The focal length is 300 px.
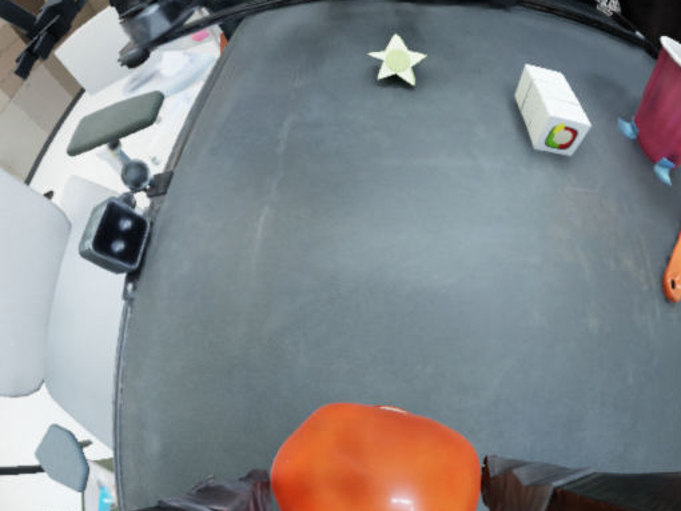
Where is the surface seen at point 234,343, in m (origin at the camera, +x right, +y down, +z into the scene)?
(-0.063, 0.052, 0.166)

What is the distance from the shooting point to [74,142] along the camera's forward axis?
40.8cm

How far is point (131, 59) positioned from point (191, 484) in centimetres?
61.0

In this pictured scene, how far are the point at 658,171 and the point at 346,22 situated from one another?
38.8 cm

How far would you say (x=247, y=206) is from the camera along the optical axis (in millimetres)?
202

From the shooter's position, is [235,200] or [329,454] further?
[235,200]

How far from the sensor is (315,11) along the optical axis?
0.326 metres

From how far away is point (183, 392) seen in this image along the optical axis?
15.8 cm

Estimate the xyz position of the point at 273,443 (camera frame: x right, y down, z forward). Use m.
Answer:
(-0.038, 0.104, 0.141)

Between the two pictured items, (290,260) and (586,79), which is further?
(586,79)

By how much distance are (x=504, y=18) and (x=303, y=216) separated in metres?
0.404

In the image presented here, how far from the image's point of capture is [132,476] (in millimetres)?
136

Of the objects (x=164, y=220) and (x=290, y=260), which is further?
(x=164, y=220)

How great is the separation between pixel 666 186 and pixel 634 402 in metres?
0.210

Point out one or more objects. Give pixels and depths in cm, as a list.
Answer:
- white sushi slice (560, 126): 16.0 cm
- red plastic party cup (648, 127): 15.5 cm
- green toy star fruit (398, 66): 21.3 cm

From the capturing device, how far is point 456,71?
233 mm

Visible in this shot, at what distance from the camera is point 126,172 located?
0.645 feet

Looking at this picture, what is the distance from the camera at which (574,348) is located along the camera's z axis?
13.4 centimetres
